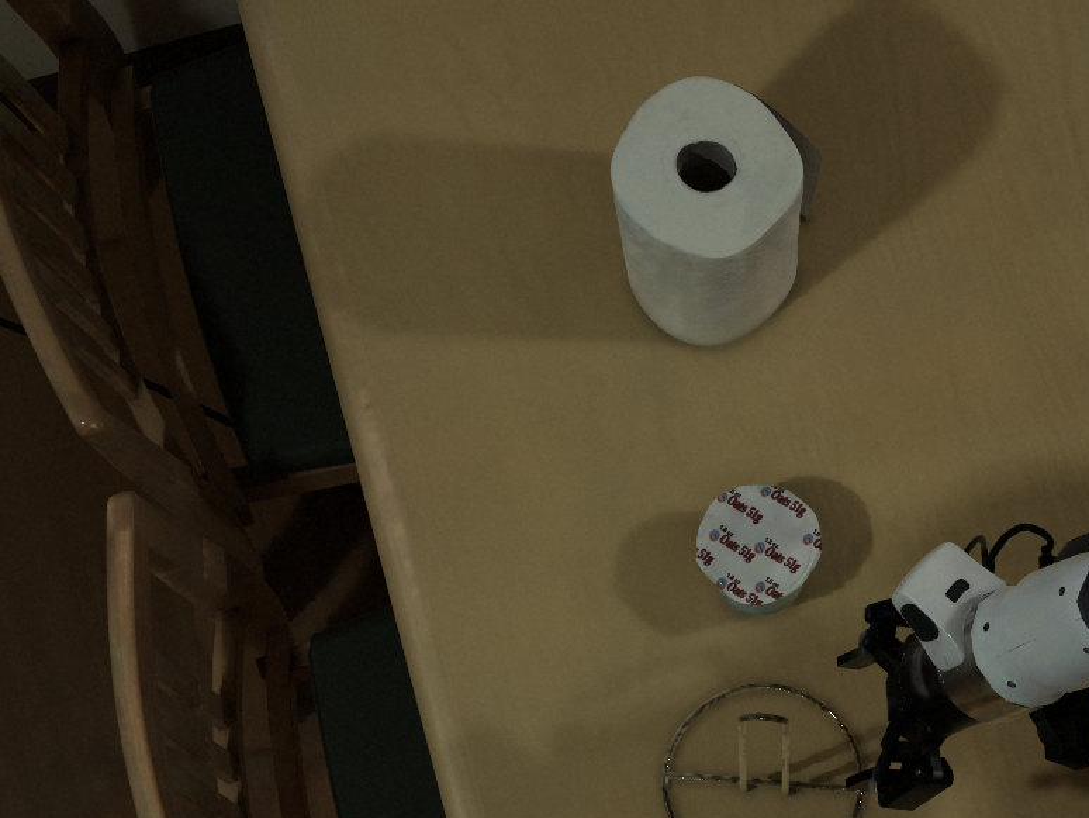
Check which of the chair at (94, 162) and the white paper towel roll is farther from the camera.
The chair
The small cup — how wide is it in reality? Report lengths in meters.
Approx. 0.09 metres
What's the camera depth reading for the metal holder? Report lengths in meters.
Approx. 3.78 metres
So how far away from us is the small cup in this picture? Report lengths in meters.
Approx. 3.97 metres
